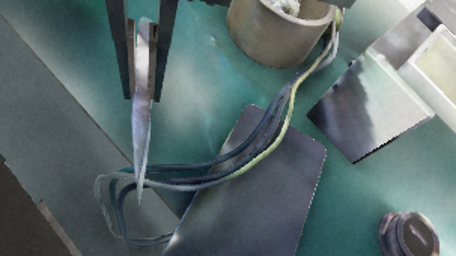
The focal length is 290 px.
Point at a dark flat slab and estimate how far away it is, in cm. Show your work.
Position in the image: (212, 246)
Edge pixels: (194, 196), (297, 243)
Size in the image = √((297 - 194)² + (243 - 196)²) = 113 px
True size ≈ 7.8 cm
Distance from the camera = focal length · true size / size in the image = 290 · 7.8 / 113 = 20.0 cm
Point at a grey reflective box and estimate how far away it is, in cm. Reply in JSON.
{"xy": [380, 104], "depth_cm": 21.0}
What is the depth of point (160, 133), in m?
0.209
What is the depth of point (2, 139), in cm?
82.0
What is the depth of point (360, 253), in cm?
23.1
